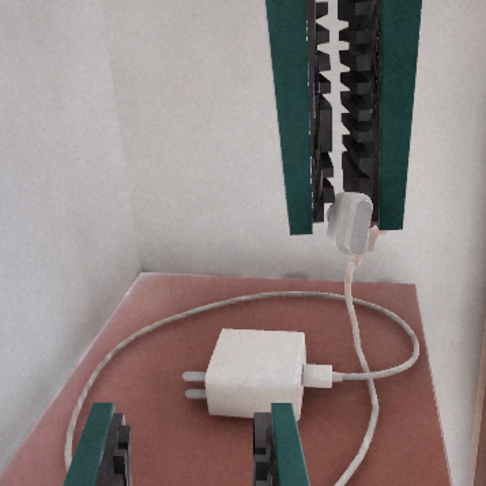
Along the approach axis only, how far from the fingertips to the white charger plug near [255, 355]? (Unit: mm) Answer in a sentence. Answer: The white charger plug near [255, 355] is 174 millimeters ahead.
Along the approach axis only, how far from the fingertips to the white charging cable plug near [326, 380]? (Unit: mm) Answer in a sentence. Answer: The white charging cable plug near [326, 380] is 163 millimeters ahead.
Along the approach axis only, how far from the fingertips to point [165, 376]? (Unit: mm) Answer in a sentence. Answer: Point [165, 376] is 194 millimeters ahead.
Along the approach axis only, how far from the fingertips to point [375, 184]? (Unit: mm) Answer in a sentence. Answer: Point [375, 184] is 11 millimeters ahead.
Looking at the gripper, is the white charging cable plug near [326, 380] off to its left or its right? Tell me briefly. Answer: Should be right.
Measure the sideways offset of the white charger plug near [255, 355] from the jaws. (Unit: mm) Tell me briefly. Answer: About 22 millimeters to the right.
